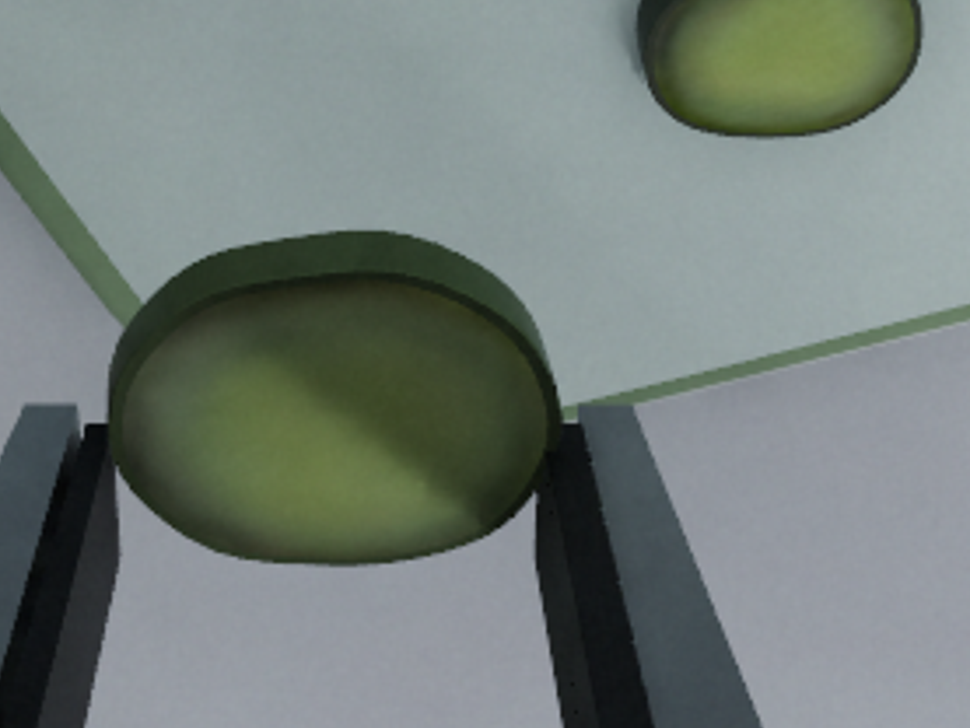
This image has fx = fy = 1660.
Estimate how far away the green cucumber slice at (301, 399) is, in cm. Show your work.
Real size ≈ 3.2 cm
Edges: (108, 399), (560, 399)
Size in the image = 560 - 108 = 452 px
Distance from the camera = focal length * real size / size in the image = 1660 * 3.2 / 452 = 11.8 cm
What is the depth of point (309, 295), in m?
0.11
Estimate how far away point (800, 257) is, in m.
0.23
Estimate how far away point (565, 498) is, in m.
0.12
